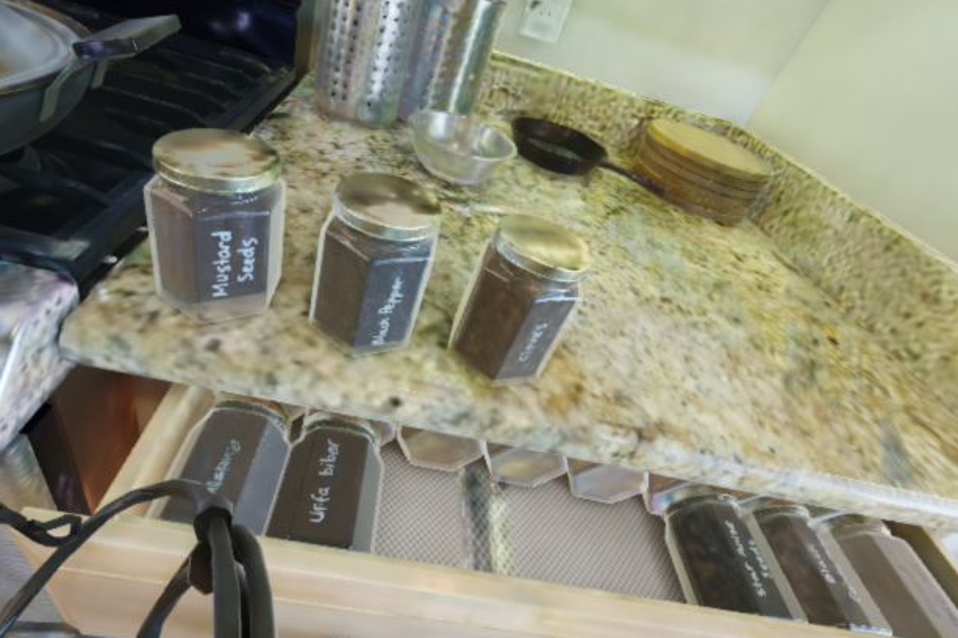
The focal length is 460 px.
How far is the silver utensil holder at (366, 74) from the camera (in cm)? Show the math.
Physical size ≈ 11.5 cm
Edge pixels: (320, 30), (410, 51)
Size in pixels = √((410 − 320)² + (51 − 30)²) = 92 px
Depth = focal length × physical size / size in pixels = 460 × 11.5 / 92 = 57.5 cm
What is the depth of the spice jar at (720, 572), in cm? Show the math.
Physical size ≈ 7.6 cm
Edge pixels: (684, 592), (770, 547)
Size in pixels = √((770 − 684)² + (592 − 547)²) = 97 px
Depth = focal length × physical size / size in pixels = 460 × 7.6 / 97 = 36.0 cm
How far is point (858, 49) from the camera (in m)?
0.657
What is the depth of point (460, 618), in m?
0.251
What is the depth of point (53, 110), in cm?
28.3
